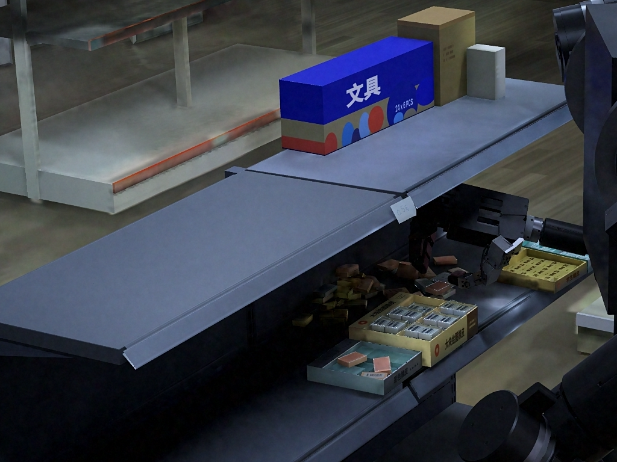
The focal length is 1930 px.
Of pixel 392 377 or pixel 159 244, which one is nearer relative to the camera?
pixel 159 244

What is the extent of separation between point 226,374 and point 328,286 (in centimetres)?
33.7

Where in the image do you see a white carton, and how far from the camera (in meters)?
(478, 74), 3.505 meters

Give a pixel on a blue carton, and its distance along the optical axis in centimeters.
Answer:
[354, 80], 325.5 centimeters

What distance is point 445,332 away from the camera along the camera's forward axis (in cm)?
319.4

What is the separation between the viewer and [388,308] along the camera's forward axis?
3.292m

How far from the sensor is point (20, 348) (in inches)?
100.96

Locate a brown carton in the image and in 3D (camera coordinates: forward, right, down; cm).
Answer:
(458,33), at (348.3, 27.0, -35.6)

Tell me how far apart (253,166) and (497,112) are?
0.505m

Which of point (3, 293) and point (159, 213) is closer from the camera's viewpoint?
point (3, 293)

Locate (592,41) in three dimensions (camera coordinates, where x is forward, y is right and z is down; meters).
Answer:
(2.557, 0.377, -0.252)

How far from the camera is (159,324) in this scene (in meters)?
2.542

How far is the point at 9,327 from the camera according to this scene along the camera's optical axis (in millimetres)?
2561

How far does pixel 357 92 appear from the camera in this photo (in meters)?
3.268

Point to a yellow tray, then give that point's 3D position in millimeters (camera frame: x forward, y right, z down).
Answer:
[511,275], at (3508, 370, 82)

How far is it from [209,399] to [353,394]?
0.229m

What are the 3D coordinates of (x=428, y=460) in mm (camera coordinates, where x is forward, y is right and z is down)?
(3696, 230, 441)

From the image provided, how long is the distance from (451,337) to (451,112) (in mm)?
451

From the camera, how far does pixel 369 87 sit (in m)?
3.296

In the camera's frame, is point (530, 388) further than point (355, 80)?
No

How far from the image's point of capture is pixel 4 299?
265.0 cm
